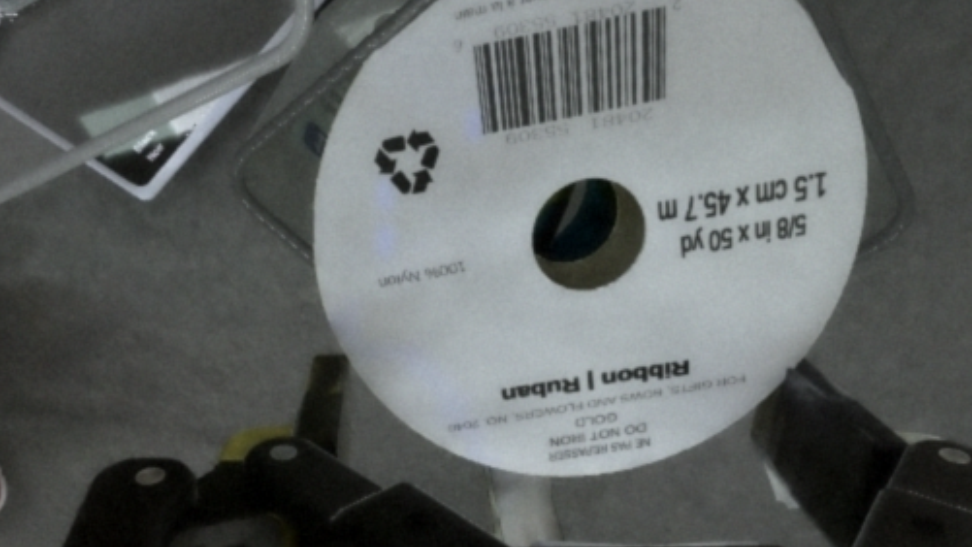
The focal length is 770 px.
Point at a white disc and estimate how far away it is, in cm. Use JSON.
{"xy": [499, 322], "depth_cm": 14.4}
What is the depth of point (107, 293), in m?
0.271
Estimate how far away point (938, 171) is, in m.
0.233
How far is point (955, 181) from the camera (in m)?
0.236
